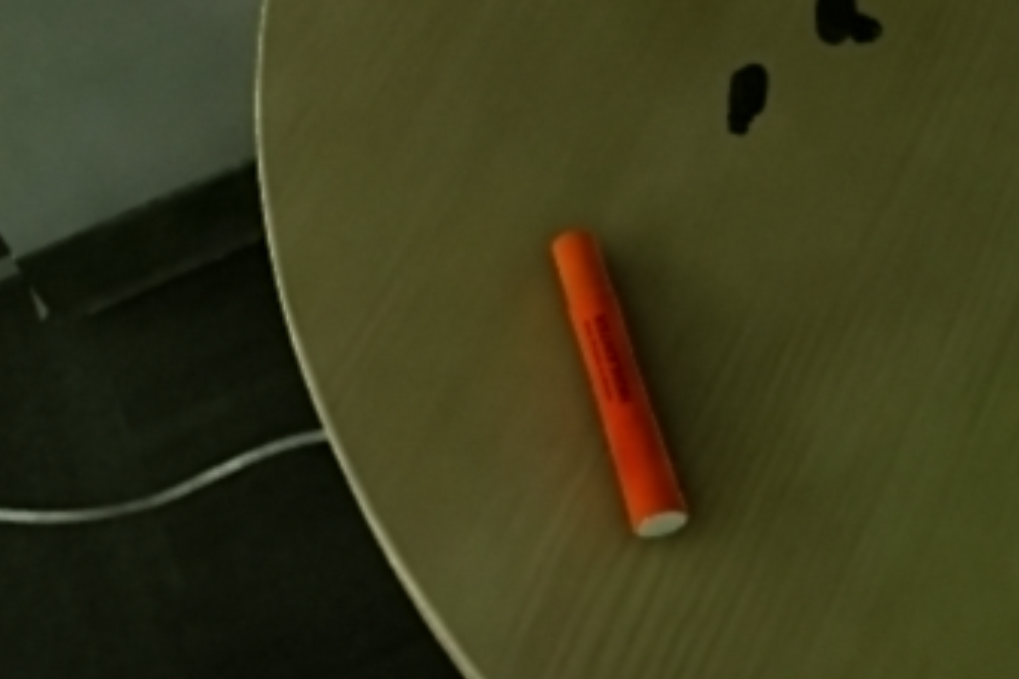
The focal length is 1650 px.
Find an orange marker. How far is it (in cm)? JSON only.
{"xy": [646, 513], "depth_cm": 53.9}
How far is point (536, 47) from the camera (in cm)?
65.4
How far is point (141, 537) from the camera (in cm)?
142.6
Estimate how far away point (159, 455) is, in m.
1.46
